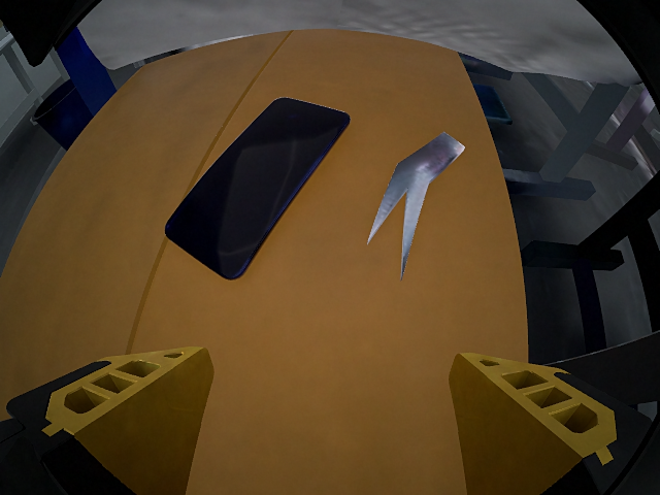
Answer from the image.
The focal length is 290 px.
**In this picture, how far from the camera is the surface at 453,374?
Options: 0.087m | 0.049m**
0.087m

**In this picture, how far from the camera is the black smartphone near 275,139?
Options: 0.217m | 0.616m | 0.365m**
0.217m

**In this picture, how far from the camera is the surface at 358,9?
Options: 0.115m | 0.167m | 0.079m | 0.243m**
0.243m

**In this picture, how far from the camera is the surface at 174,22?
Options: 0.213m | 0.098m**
0.213m

